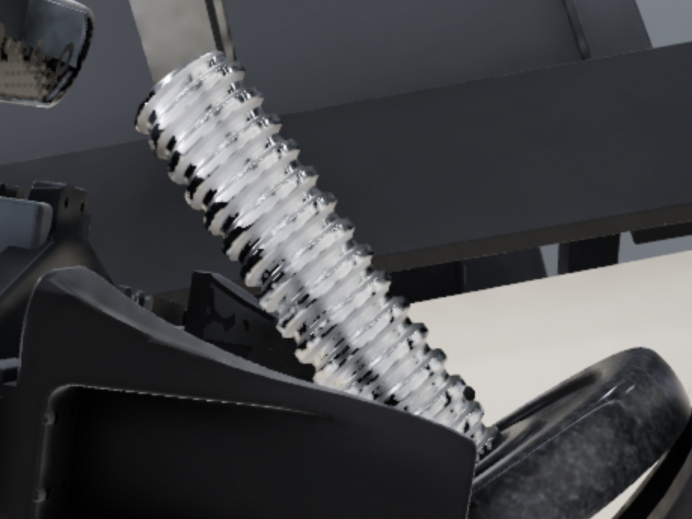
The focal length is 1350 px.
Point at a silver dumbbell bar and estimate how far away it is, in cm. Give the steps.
Pixel: (237, 145)
Endpoints: (263, 310), (357, 244)
Apparent size = sqrt((357 - 263)^2 + (310 - 244)^2) = 115 px
Physical size ≈ 2.2 cm
Distance = focal length * physical size / apparent size = 1350 * 2.2 / 115 = 25.8 cm
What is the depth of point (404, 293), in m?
1.002
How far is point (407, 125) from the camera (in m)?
0.626
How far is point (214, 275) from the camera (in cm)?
33.2
